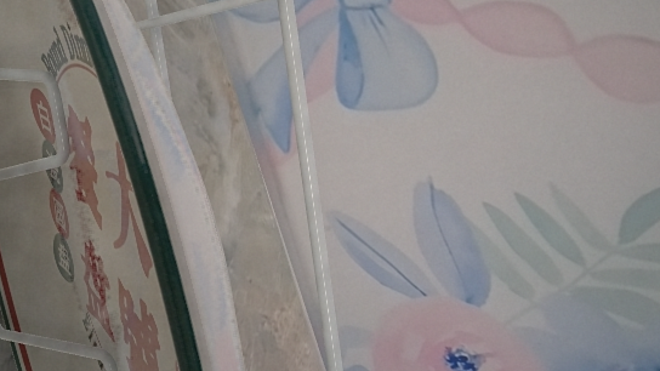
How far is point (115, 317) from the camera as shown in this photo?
0.517 ft

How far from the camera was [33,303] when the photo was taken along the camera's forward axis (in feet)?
0.683

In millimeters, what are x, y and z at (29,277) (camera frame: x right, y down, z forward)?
(-111, 34, 208)

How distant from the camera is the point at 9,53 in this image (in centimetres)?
16.9

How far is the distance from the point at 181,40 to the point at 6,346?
178 mm

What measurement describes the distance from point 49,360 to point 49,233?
0.047m

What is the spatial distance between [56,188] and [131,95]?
138 mm

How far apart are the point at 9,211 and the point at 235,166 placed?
6.36 inches

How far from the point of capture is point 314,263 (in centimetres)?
20.8

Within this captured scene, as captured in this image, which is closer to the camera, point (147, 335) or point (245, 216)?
point (147, 335)

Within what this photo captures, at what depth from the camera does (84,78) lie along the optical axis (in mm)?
133

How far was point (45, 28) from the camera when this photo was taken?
144 millimetres

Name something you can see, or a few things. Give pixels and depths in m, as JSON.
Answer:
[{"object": "white wire dish rack", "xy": [55, 102], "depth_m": 0.152}]

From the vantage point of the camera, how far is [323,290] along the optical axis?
0.208 metres

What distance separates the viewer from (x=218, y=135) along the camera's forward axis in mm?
342

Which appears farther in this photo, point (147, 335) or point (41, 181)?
point (41, 181)

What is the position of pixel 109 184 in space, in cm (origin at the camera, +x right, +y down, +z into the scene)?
(-5.2, 0.0, 13.7)

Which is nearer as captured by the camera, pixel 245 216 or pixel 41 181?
pixel 41 181
